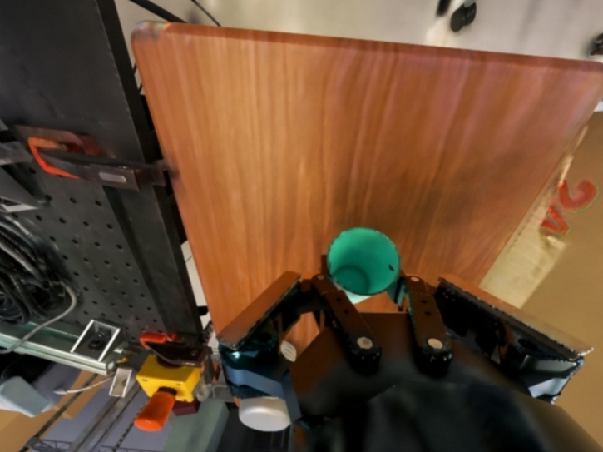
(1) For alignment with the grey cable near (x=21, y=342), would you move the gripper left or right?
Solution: My answer: left.
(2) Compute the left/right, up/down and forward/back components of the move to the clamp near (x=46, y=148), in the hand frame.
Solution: Head 26.0 cm left, 9.1 cm up and 3.1 cm forward.
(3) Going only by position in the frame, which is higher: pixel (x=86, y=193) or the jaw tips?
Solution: Pixel (x=86, y=193) is higher in the frame.
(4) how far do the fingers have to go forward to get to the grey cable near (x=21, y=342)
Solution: Still 3.6 cm.
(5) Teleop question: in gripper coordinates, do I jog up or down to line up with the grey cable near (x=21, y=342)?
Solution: In the tool frame, pointing straight at the grey cable near (x=21, y=342) requires the gripper to move down.
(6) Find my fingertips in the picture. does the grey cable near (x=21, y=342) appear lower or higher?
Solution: The grey cable near (x=21, y=342) is lower in the picture.
